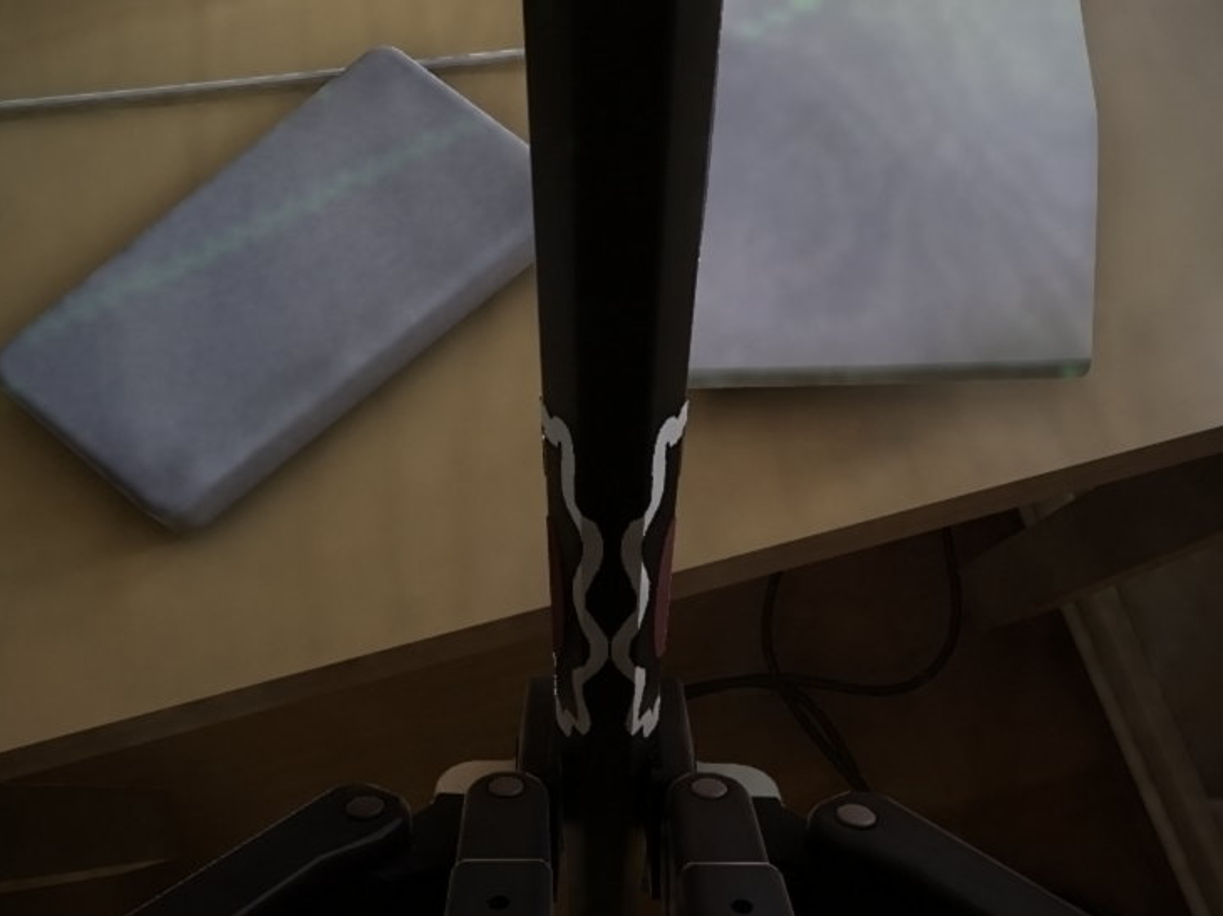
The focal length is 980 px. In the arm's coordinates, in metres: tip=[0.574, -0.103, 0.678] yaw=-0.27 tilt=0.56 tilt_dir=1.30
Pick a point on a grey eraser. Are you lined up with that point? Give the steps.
Grey eraser: at (347, 267)
Going straight down, the gripper lands at: (582, 783)
Gap right in the picture: about -0.051 m
Gap up in the picture: about 0.088 m
Picture right, in the arm's axes = (cos(yaw), sin(yaw)) = (cos(-0.27), sin(-0.27)) = (0.964, -0.267)
Picture up, in the arm's axes = (-sin(yaw), cos(yaw)) = (0.267, 0.964)
Move = gap right * picture right + gap up * picture up = -0.051 * (0.964, -0.267) + 0.088 * (0.267, 0.964) = (-0.026, 0.098) m
Goal = tip + move = (0.574, -0.103) + (-0.026, 0.098) = (0.548, -0.005) m
Distance to move = sqrt((-0.026)^2 + 0.098^2) = 0.101 m
Lined up (within 0.02 m)? 0.101 >= 0.02, so no
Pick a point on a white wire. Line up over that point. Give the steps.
White wire: at (315, 76)
Going straight down, the gripper lands at: (582, 783)
Gap right in the picture: about -0.066 m
Gap up in the picture: about 0.146 m
Picture right, in the arm's axes = (cos(yaw), sin(yaw)) = (cos(-0.27), sin(-0.27)) = (0.964, -0.267)
Picture up, in the arm's axes = (-sin(yaw), cos(yaw)) = (0.267, 0.964)
Move = gap right * picture right + gap up * picture up = -0.066 * (0.964, -0.267) + 0.146 * (0.267, 0.964) = (-0.025, 0.158) m
Goal = tip + move = (0.574, -0.103) + (-0.025, 0.158) = (0.549, 0.055) m
Distance to move = sqrt((-0.025)^2 + 0.158^2) = 0.160 m
Lined up before the move (within 0.02 m)? 0.160 >= 0.02, so no
